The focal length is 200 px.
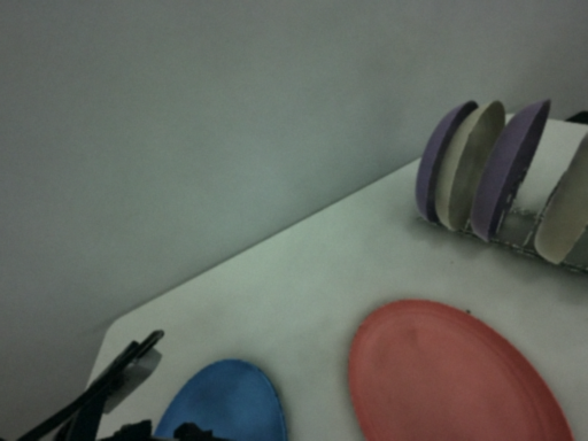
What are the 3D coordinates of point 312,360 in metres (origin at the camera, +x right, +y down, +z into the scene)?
(0.029, 0.217, 0.305)

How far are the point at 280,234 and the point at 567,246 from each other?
448 millimetres

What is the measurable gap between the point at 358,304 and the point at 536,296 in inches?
9.26

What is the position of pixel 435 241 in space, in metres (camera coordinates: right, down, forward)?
(0.265, 0.040, 0.366)

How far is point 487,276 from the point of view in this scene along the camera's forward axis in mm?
303

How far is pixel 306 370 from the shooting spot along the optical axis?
0.979 feet

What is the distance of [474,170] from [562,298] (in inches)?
9.05

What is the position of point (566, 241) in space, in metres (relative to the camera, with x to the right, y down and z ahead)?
(0.295, 0.023, 0.212)

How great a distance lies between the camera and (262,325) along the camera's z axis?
1.205 feet

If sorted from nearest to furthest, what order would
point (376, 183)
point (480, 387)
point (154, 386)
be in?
point (480, 387) < point (154, 386) < point (376, 183)

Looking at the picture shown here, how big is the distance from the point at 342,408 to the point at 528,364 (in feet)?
0.71

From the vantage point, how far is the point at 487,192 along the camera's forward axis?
243 mm

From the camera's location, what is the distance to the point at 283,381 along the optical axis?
298mm

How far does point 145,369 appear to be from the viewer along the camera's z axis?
16.7 centimetres

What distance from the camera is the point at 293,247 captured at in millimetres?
470

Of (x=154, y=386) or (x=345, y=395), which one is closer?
(x=345, y=395)

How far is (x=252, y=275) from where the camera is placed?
1.494 ft

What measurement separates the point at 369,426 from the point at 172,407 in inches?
11.09

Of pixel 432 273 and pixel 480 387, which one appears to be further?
pixel 432 273

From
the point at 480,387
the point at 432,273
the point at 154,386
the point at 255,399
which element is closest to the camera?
the point at 480,387

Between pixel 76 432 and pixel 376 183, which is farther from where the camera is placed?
pixel 376 183

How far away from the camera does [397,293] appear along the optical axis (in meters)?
0.33

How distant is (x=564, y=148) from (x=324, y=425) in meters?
0.69
